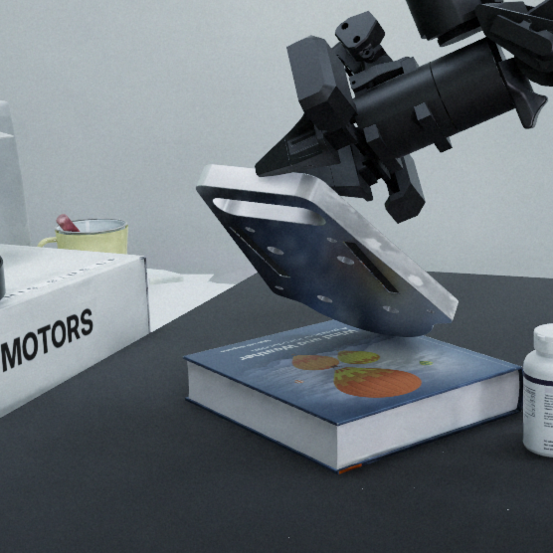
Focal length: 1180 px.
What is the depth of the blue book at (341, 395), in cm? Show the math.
Real size ≈ 24.3 cm
Edge pixels: (230, 422), (496, 358)
Size in the image = √((496 - 230)² + (422 - 358)²) = 274 px
Distance = focal length × real size / size in the image = 1180 × 24.3 / 274 = 104.6 cm
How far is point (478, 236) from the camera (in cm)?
230.6
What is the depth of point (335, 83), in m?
0.81
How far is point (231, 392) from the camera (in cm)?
104.0
